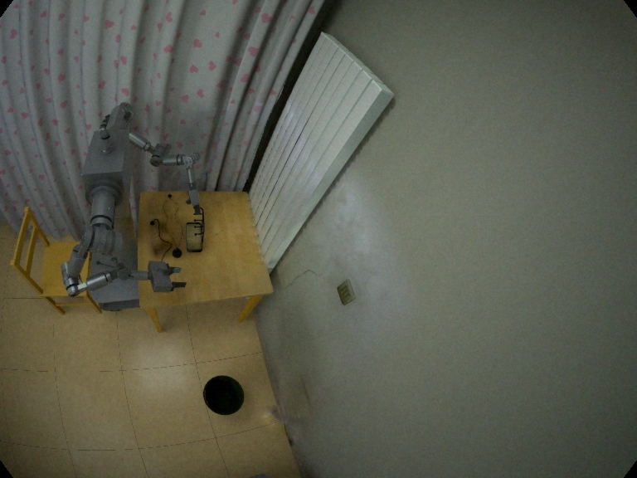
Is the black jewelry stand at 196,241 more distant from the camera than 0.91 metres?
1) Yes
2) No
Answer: 1
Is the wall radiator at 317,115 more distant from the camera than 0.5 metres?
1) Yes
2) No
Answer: 1
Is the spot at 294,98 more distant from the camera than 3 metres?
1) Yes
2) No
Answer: 2
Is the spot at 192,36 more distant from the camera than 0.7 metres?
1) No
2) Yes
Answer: 2
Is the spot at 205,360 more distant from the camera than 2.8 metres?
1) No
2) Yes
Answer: 1
